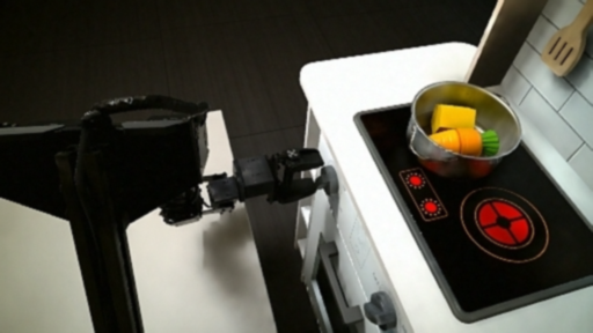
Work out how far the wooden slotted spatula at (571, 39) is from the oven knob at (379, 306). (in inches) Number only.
13.8
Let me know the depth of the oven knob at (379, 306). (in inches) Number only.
17.1
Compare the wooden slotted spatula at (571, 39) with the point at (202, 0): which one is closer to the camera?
wooden slotted spatula at (571, 39)
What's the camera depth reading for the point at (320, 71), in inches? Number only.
22.9
